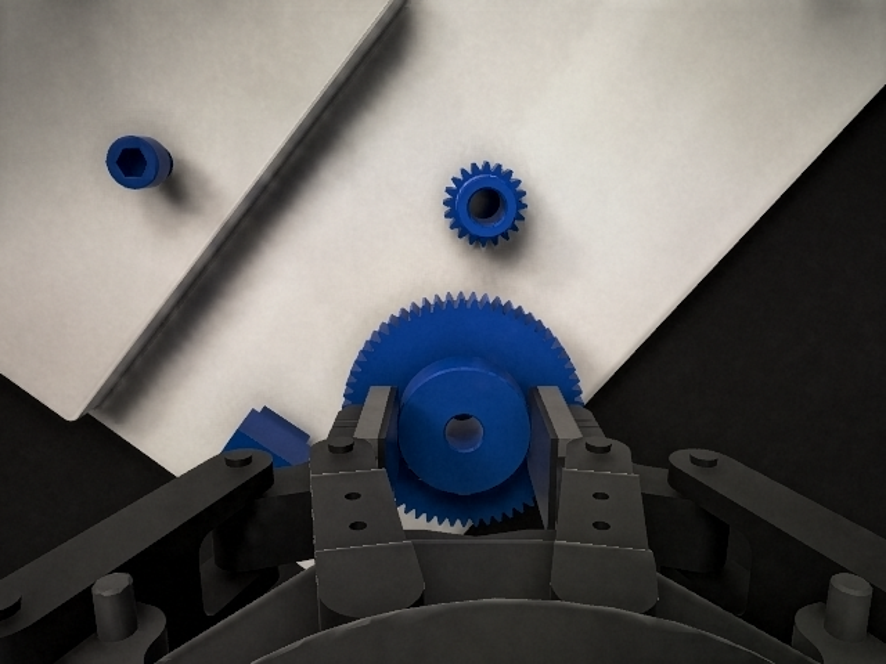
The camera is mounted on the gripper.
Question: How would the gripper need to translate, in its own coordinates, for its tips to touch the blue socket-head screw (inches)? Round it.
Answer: left by 3 inches, up by 3 inches, forward by 1 inch

